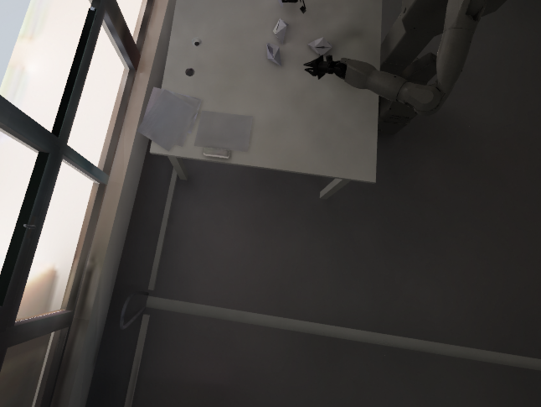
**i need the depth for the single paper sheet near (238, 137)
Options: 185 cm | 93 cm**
185 cm

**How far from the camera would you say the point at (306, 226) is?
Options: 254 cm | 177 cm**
254 cm

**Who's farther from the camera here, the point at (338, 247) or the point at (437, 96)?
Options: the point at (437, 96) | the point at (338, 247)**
the point at (338, 247)

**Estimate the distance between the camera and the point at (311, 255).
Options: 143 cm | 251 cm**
251 cm

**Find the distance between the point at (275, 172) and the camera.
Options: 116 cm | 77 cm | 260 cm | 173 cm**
260 cm

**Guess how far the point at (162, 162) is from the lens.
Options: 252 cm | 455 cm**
252 cm

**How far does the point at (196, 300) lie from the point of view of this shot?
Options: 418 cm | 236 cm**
236 cm

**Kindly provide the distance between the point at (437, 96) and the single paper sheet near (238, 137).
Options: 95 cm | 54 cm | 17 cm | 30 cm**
95 cm

